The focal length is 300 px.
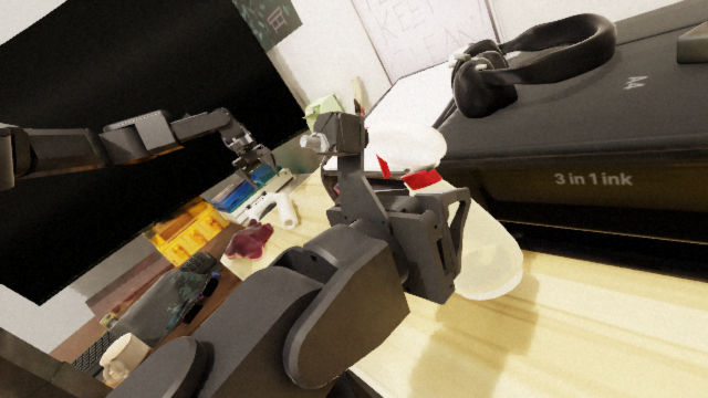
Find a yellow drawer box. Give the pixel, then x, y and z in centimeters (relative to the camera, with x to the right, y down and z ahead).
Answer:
(195, 227), at (-62.5, 11.1, 118.0)

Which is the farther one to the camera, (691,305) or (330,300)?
(691,305)

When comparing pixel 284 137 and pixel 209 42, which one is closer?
pixel 209 42

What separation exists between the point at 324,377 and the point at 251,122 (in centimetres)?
102.0

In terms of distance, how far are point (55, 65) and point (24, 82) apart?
0.327ft

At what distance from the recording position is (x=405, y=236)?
7.63 inches

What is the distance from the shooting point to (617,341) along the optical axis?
0.27 metres

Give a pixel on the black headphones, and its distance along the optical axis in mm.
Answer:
(476, 93), 381 mm

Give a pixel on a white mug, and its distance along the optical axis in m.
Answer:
(129, 357), 0.694 m

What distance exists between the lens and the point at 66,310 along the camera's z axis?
1389mm

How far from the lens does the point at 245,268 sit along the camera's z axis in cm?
76.0

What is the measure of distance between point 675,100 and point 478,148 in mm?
159

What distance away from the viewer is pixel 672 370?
9.47 inches

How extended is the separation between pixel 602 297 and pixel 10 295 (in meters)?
2.00

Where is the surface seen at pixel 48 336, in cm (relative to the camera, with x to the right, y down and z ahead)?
(-138.3, 62.3, 135.5)

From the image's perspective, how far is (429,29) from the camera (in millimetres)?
647

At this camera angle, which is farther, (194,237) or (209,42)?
(194,237)

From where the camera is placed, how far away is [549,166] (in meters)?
0.29

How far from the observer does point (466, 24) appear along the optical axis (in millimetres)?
594

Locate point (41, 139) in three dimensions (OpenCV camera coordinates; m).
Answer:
(-0.597, -0.113, 0.573)
